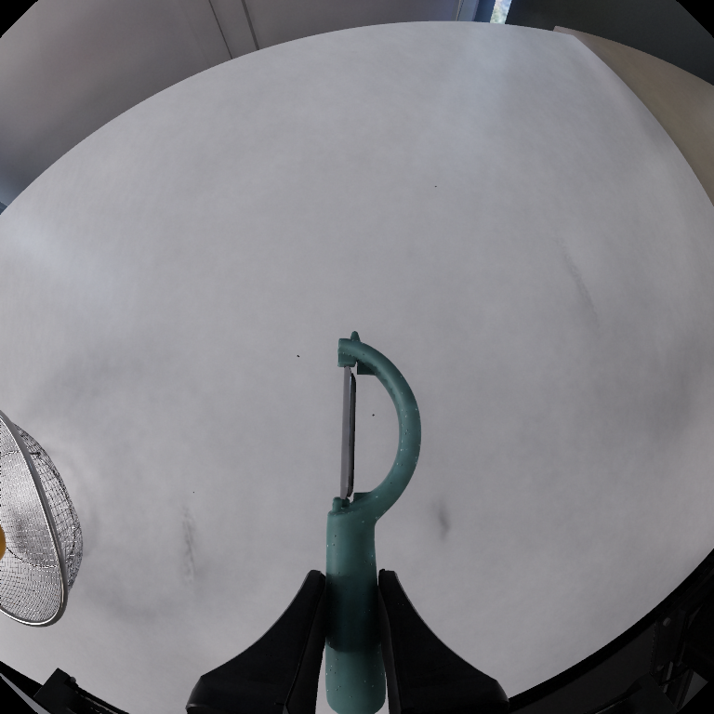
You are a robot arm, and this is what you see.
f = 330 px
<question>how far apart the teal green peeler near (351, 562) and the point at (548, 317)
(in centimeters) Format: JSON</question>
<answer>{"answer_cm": 20.4}</answer>
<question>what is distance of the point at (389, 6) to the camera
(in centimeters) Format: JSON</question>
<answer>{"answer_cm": 48.4}</answer>
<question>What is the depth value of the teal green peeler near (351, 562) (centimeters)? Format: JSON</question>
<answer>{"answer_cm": 9.7}</answer>
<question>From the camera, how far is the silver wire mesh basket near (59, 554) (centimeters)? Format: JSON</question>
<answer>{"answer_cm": 12.9}</answer>
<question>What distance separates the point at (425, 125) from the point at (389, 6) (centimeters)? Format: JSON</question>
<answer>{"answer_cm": 71.2}</answer>
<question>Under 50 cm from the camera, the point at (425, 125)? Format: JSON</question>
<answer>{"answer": true}</answer>
